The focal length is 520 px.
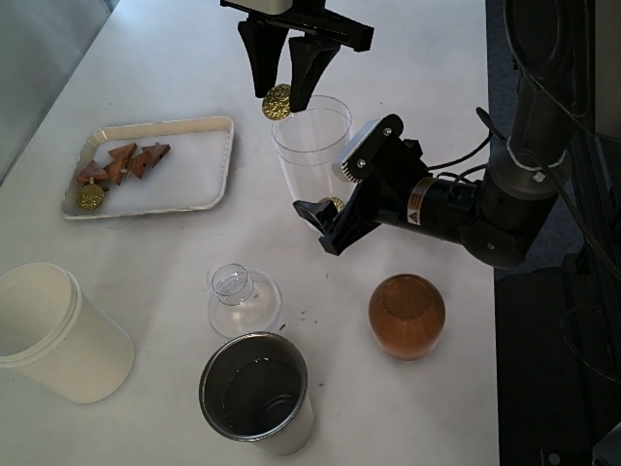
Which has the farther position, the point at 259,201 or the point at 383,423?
the point at 259,201

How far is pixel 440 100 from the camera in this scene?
747 millimetres

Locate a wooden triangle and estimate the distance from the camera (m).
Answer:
(141, 164), 0.744 m

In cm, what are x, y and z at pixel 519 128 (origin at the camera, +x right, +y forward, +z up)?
(13.6, 33.4, 6.8)

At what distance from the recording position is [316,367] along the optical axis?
1.800 feet

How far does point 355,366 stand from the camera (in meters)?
0.542

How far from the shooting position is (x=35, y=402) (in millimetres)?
580

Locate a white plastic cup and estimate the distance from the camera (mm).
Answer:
(33, 318), 552 mm

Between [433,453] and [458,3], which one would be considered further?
[458,3]

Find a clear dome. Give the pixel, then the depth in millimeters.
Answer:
(226, 316), 548 millimeters

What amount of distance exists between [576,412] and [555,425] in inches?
2.02

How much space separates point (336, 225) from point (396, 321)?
11.8 cm

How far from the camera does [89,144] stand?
2.616ft

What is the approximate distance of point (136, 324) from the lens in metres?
0.616

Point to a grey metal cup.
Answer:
(254, 376)

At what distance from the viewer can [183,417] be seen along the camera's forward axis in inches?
21.33

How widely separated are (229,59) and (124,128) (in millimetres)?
217

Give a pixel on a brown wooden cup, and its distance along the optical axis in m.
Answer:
[410,309], 0.482 m

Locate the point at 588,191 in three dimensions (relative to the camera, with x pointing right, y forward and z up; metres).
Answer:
(0.350, 0.645, 0.052)

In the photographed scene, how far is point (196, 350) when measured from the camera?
0.583m

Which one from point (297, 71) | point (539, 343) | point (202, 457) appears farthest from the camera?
point (539, 343)

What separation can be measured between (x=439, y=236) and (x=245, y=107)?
0.439 meters
